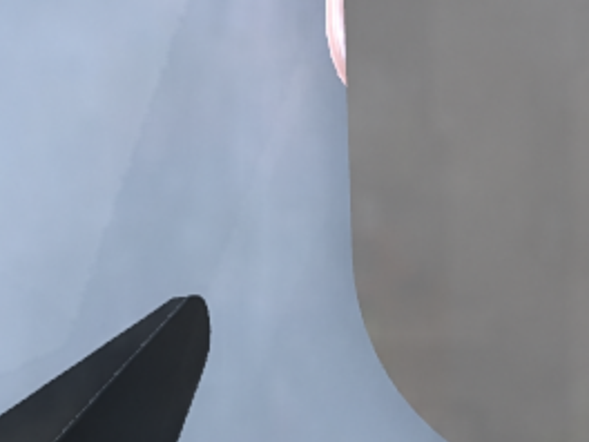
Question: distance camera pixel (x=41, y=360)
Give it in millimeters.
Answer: 192 millimeters

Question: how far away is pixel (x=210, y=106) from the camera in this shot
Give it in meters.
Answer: 0.16 meters

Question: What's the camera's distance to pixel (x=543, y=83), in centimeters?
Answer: 9 centimeters

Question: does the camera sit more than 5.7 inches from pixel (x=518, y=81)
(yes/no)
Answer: no

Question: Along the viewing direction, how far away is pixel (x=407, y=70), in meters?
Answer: 0.10 meters

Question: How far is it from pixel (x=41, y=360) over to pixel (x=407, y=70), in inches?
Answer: 5 inches

